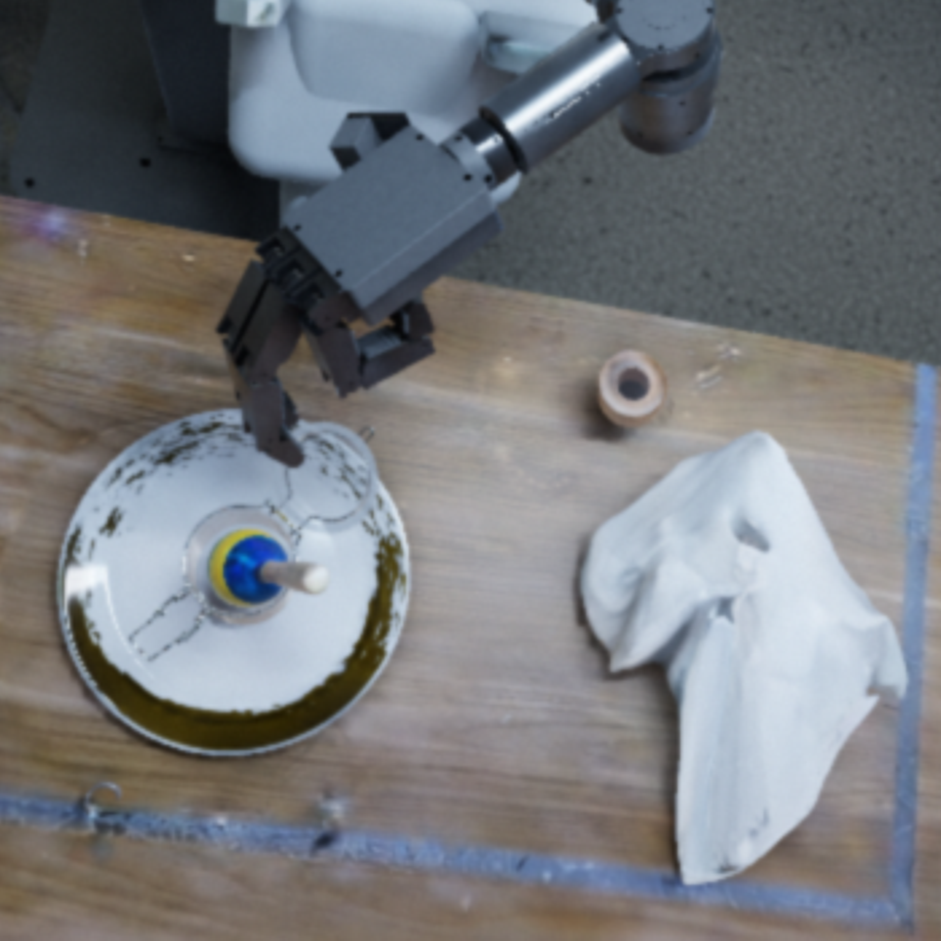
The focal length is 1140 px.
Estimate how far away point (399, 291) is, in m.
0.658
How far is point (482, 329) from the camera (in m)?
0.956
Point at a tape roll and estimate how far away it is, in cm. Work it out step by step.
Pixel: (641, 399)
Opposite edges: (622, 352), (642, 424)
Span in the image = √((642 - 622)² + (424 - 352)²) = 75 px
Actual span ≈ 5.9 cm
Depth = focal length × actual span / span in the image = 1140 × 5.9 / 75 = 89.7 cm
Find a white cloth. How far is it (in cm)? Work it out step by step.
Pixel: (735, 565)
Opposite edges: (681, 462), (809, 811)
Span in the image = √((809 - 681)² + (811 - 462)²) = 372 px
Actual span ≈ 27.8 cm
Depth = focal length × actual span / span in the image = 1140 × 27.8 / 372 = 85.2 cm
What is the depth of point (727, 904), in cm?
85.8
